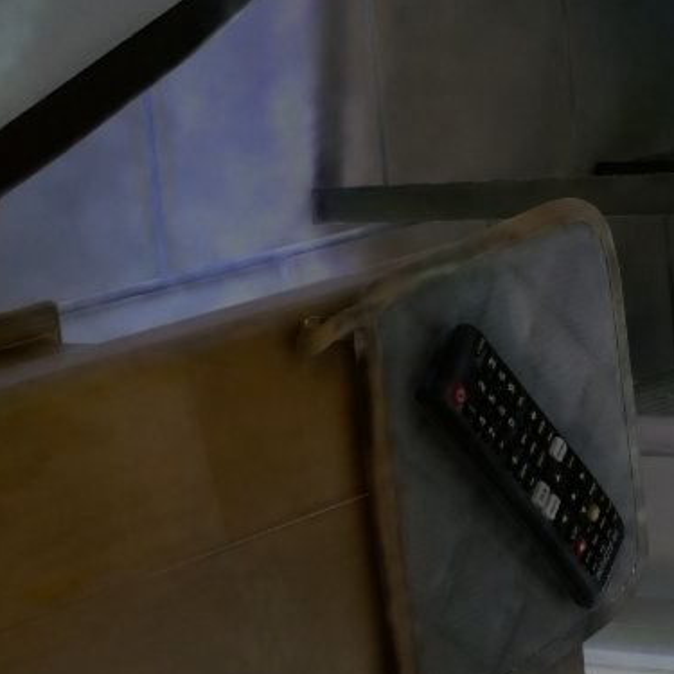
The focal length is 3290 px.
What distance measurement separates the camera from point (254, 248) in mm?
2757

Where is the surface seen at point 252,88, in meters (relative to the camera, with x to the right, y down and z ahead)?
(-0.071, -0.207, 2.754)

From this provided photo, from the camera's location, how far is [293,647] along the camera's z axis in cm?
137.0

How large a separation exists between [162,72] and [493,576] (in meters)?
0.80

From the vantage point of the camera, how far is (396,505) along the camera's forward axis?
1.41m

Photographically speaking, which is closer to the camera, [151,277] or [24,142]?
[24,142]

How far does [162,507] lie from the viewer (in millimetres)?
1299

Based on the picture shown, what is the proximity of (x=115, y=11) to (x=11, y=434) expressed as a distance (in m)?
0.56

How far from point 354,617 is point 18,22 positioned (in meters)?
0.75

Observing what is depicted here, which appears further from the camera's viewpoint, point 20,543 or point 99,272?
point 99,272

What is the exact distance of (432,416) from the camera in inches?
55.61

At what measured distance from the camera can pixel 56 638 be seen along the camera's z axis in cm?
125.0

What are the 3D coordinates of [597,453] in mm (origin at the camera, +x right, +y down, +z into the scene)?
(122, 55, 1534)

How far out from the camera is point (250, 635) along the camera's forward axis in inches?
53.01

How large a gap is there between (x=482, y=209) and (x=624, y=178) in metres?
0.14

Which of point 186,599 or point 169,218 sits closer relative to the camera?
point 186,599

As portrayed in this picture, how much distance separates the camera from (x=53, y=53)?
68.6cm
